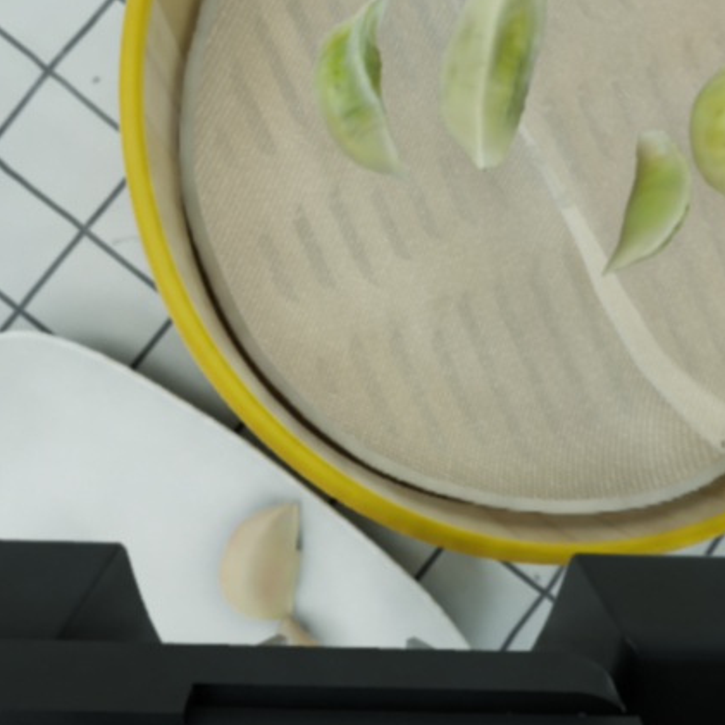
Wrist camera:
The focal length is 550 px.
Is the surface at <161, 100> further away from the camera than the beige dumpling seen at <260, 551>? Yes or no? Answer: No
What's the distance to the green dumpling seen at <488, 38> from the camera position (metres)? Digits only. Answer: 0.17
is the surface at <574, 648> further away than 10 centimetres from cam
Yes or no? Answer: No
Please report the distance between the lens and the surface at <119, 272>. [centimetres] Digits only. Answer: 21
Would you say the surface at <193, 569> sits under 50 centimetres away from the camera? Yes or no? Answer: Yes
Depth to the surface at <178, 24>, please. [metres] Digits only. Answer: 0.17
